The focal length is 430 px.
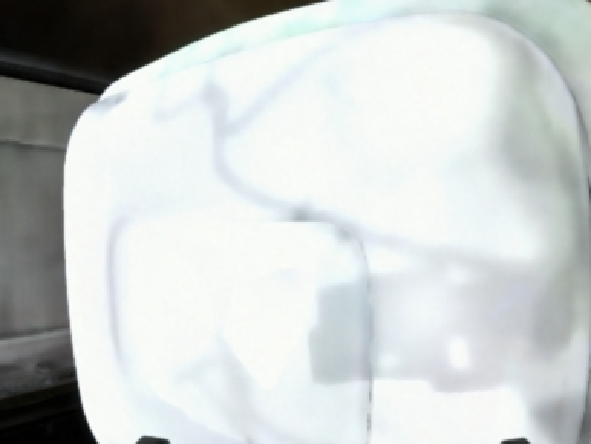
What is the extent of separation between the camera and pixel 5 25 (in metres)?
0.304

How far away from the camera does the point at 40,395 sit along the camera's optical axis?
1.217ft

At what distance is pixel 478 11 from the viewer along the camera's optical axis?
5.56 inches

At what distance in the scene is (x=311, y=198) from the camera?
16.2cm

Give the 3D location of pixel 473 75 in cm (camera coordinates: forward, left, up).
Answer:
(13.1, -6.0, 4.9)

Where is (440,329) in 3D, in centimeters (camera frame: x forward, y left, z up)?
(13.8, -4.8, -3.7)

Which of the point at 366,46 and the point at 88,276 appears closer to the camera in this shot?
the point at 366,46

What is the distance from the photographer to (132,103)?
0.767 ft

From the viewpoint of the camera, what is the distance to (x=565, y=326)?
4.67 inches

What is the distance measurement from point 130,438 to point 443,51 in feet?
0.926

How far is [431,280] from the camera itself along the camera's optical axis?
5.48 inches

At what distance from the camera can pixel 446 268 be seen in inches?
5.38

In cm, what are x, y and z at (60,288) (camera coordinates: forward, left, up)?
(38.8, 23.6, -7.0)

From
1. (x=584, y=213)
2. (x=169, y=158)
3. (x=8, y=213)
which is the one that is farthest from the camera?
(x=8, y=213)

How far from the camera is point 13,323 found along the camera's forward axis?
0.343 m

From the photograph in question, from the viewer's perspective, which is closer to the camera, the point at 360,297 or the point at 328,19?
the point at 360,297

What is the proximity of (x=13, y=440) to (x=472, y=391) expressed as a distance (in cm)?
38.2

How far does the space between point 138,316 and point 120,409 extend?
0.257 ft

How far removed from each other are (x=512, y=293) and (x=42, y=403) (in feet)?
1.395

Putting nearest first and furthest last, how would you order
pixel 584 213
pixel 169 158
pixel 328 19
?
1. pixel 584 213
2. pixel 328 19
3. pixel 169 158

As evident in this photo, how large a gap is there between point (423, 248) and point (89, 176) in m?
0.215

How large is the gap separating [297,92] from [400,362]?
4.36 inches

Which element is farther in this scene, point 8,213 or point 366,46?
point 8,213
